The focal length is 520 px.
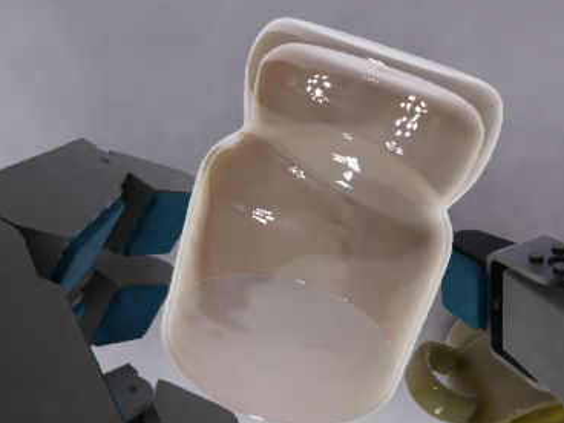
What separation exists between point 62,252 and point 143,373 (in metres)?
0.221

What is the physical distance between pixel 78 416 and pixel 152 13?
0.566ft

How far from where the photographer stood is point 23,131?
0.772 ft

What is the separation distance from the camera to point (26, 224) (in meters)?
0.102

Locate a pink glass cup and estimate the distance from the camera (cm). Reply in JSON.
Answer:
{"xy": [339, 316], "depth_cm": 12.3}

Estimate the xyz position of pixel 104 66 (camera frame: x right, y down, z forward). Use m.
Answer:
(-0.071, -0.059, 0.219)

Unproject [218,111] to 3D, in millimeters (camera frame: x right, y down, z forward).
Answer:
(-26, -43, 225)

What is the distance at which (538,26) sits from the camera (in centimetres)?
19.8

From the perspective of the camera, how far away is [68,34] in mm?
213

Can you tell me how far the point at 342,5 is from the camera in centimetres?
20.0

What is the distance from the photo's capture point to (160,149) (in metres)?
0.236

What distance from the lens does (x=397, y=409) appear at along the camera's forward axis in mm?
315

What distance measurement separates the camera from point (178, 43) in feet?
0.695
